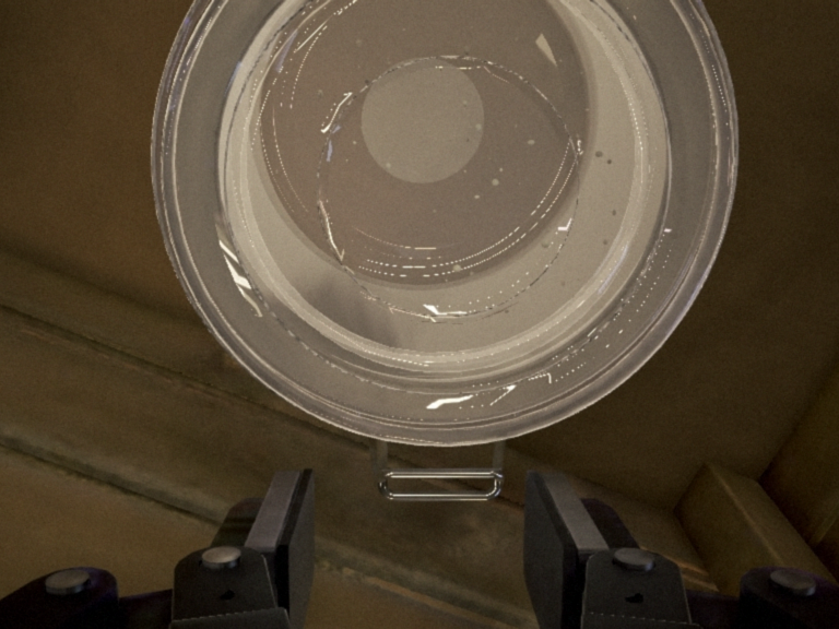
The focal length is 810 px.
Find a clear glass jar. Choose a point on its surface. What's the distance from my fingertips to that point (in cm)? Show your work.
Where the fingertips would meet: pixel (418, 519), depth ≈ 15.4 cm
Clear glass jar: pixel (394, 143), depth ≈ 12.5 cm
Forward = object depth - fingertip depth = 12.5 - 15.4 = -2.9 cm
Right of the fingertips ≈ -0.4 cm
Down from the fingertips ≈ -6.5 cm
Total distance = √(forward² + right² + down²) = √((-2.9)² + (-0.4)² + (-6.5)²) = 7.1 cm
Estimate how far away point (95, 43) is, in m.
0.22
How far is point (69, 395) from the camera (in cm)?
18.5
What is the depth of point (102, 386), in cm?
19.4
